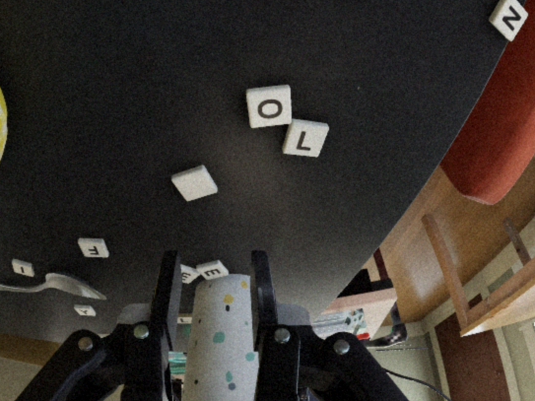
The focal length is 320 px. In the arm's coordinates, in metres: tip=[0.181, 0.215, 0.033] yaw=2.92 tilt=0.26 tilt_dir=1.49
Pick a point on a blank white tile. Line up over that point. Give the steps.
Blank white tile: at (204, 186)
Where the gripper would land: (214, 187)
Error right in the picture ≈ -0.006 m
Error up in the picture ≈ 0.002 m
Picture right, in the arm's axes = (cos(yaw), sin(yaw)) = (cos(2.92), sin(2.92)) = (-0.976, 0.220)
Picture up, in the arm's axes = (-sin(yaw), cos(yaw)) = (-0.220, -0.976)
Move = error right · picture right + error up · picture up = -0.006 · (-0.976, 0.220) + 0.002 · (-0.220, -0.976) = (0.005, -0.003) m
Target = tip + move = (0.181, 0.215) + (0.005, -0.003) = (0.186, 0.212) m
Length of the move = √(0.005² + (-0.003)²) = 0.006 m
Lined up before moving (within 0.02 m)? 0.006 < 0.02, so yes
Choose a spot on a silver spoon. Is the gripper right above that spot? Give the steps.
Silver spoon: at (66, 280)
Where the gripper would land: (214, 187)
Error right in the picture ≈ -0.134 m
Error up in the picture ≈ -0.107 m
Picture right, in the arm's axes = (cos(yaw), sin(yaw)) = (cos(2.92), sin(2.92)) = (-0.976, 0.220)
Picture up, in the arm's axes = (-sin(yaw), cos(yaw)) = (-0.220, -0.976)
Move = error right · picture right + error up · picture up = -0.134 · (-0.976, 0.220) + (-0.107) · (-0.220, -0.976) = (0.154, 0.075) m
Target = tip + move = (0.181, 0.215) + (0.154, 0.075) = (0.335, 0.290) m
Length of the move = √(0.154² + 0.075²) = 0.171 m
Lined up (within 0.02 m)? 0.171 ≥ 0.02, so no
